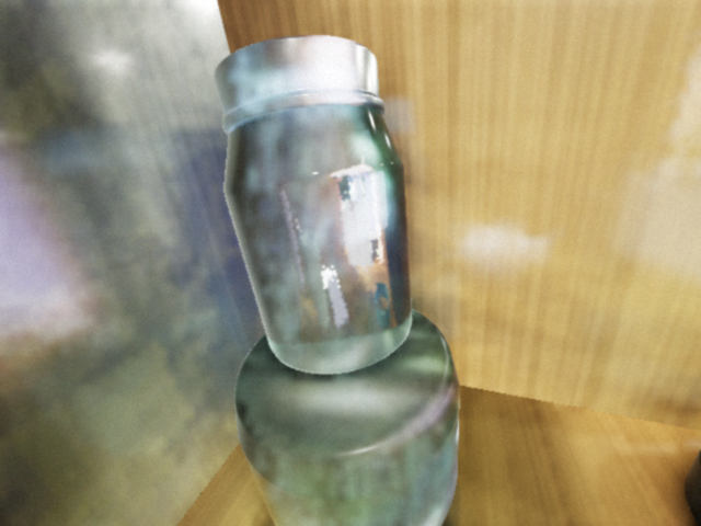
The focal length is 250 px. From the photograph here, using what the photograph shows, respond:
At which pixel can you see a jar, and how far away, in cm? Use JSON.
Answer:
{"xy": [275, 102], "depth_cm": 6.5}

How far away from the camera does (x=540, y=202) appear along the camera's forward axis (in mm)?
107

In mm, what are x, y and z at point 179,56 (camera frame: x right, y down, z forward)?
(-76, -91, 109)

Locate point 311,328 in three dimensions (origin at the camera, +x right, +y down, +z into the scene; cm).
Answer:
(-1.3, 2.2, 8.3)

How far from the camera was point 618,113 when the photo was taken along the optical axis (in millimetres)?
89

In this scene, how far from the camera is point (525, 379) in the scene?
14.0cm

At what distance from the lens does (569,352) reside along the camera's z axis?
4.94 inches

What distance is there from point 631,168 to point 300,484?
0.157 m

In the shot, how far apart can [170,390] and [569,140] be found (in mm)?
194

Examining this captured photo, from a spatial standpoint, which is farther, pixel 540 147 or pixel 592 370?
pixel 592 370

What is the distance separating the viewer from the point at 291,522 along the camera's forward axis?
80 millimetres

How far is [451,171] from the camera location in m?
0.115

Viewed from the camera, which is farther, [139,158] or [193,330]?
[193,330]

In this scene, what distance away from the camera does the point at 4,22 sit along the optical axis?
0.067m

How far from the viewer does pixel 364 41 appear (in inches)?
4.30

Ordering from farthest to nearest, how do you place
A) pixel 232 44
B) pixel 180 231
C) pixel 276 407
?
pixel 232 44 > pixel 180 231 > pixel 276 407

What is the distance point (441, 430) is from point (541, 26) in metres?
0.144

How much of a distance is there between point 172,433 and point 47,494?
3.6 centimetres
